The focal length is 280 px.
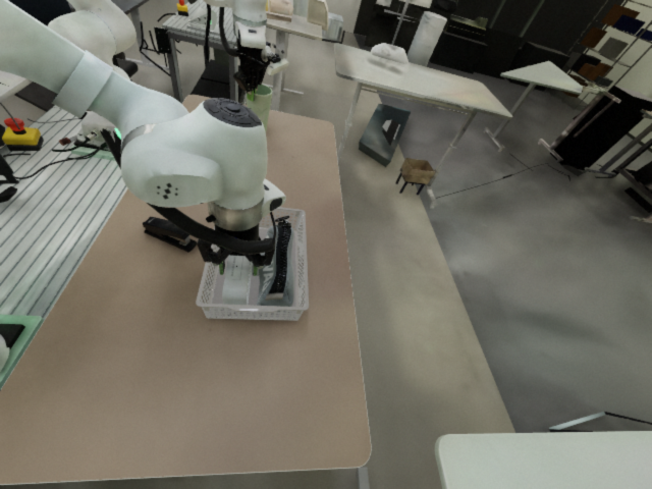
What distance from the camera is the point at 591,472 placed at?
1.846 feet

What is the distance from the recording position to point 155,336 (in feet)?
1.762

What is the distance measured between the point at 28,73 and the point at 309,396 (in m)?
0.599

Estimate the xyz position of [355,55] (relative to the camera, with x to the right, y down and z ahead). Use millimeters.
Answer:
(198, -1292, 1913)

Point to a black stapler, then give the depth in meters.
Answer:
(168, 232), 0.640 meters

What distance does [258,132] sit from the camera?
0.353m

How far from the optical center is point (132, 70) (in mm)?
1814

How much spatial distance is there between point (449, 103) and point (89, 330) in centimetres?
202.3

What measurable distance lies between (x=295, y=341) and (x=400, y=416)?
3.597 feet

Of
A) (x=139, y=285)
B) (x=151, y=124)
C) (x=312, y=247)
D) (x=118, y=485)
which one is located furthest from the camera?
(x=118, y=485)

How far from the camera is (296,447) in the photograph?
18.76 inches

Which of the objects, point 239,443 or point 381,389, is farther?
point 381,389

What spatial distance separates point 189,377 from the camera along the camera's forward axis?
507mm

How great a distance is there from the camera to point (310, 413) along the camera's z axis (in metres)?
0.513

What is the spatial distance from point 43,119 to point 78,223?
0.581 metres

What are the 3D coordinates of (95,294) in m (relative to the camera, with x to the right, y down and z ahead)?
(-0.463, 0.101, 0.561)

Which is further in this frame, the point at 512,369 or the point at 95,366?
the point at 512,369

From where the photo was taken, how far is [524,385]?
162.4 cm
